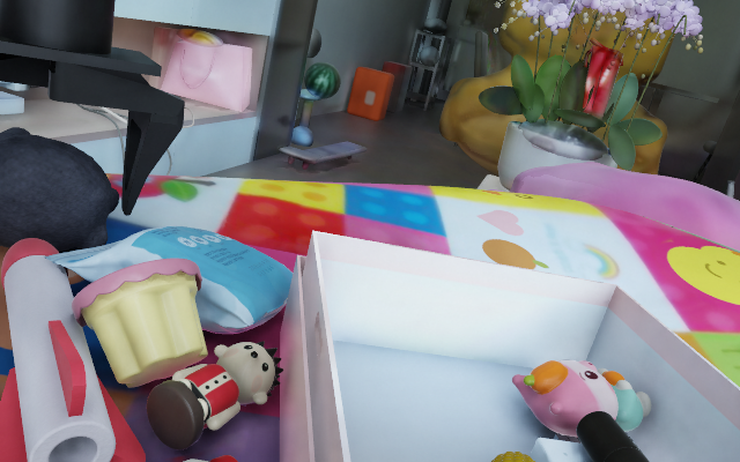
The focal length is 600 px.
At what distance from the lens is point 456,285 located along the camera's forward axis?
1.149 ft

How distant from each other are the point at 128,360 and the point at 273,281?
99 millimetres

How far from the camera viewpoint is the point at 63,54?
31.5 centimetres

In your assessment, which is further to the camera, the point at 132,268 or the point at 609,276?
the point at 609,276

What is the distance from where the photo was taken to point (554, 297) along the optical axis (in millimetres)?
362

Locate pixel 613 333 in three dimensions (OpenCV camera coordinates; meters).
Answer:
(0.146, 0.061, 0.360)

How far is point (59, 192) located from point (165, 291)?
0.129 meters

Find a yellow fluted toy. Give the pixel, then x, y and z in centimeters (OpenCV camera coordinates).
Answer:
[133,342], at (-10.0, 4.7, 25.4)

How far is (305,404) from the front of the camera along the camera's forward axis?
0.212 meters

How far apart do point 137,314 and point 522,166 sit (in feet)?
3.829

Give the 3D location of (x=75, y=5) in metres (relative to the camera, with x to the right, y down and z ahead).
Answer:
(-0.154, -0.118, 0.313)

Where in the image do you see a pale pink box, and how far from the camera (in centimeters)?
(293, 405), 24.3 centimeters

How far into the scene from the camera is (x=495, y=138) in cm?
199.2

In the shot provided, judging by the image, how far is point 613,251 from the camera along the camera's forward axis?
23.83 inches

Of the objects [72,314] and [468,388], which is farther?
[468,388]

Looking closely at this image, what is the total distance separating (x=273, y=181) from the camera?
59.8cm

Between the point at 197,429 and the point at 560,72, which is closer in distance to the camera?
the point at 197,429

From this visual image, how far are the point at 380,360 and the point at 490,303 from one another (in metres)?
0.074

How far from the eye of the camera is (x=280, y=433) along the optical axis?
0.267 meters
